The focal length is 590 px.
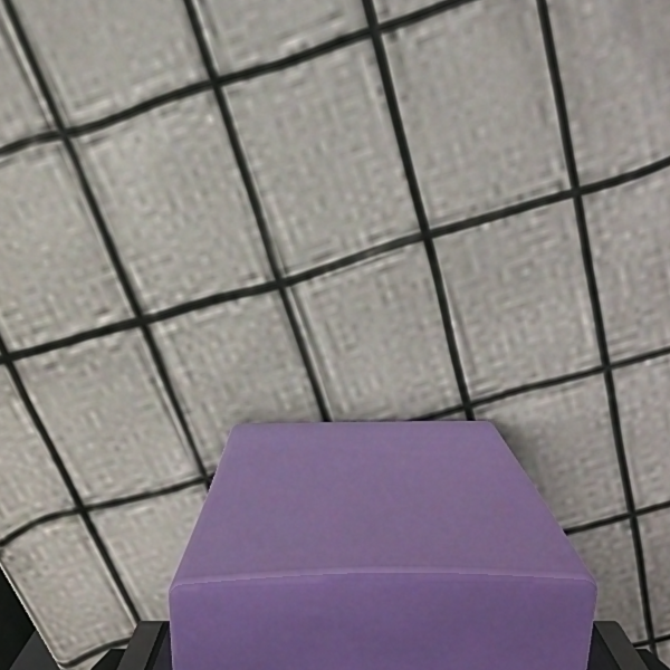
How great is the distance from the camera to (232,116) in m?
0.14

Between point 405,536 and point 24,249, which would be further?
point 24,249

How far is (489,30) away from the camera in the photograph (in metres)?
0.13

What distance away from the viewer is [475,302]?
14.9 centimetres

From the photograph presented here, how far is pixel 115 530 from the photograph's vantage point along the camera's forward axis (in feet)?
0.54

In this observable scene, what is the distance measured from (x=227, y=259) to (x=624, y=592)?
15.0cm

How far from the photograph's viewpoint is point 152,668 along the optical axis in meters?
0.11

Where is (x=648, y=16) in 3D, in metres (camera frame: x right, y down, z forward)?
(0.069, -0.070, 0.133)

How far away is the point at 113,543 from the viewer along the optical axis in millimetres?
166

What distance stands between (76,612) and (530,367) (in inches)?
5.92

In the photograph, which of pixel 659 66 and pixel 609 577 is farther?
pixel 609 577

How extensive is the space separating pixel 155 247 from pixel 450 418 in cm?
8.7

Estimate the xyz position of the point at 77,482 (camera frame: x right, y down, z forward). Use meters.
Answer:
(-0.071, 0.041, 0.161)

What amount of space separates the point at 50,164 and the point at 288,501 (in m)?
0.10

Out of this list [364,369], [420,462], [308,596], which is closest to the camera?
[308,596]

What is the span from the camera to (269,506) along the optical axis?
11.4cm

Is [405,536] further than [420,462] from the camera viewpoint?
No

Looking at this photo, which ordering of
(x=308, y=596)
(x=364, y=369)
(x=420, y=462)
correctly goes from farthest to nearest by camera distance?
(x=364, y=369) → (x=420, y=462) → (x=308, y=596)

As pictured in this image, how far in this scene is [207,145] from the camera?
139 millimetres

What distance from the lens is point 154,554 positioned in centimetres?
16.7

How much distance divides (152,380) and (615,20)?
138 millimetres

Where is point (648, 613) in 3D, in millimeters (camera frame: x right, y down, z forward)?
(95, 85, 173)

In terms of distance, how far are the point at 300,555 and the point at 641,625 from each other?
0.449ft
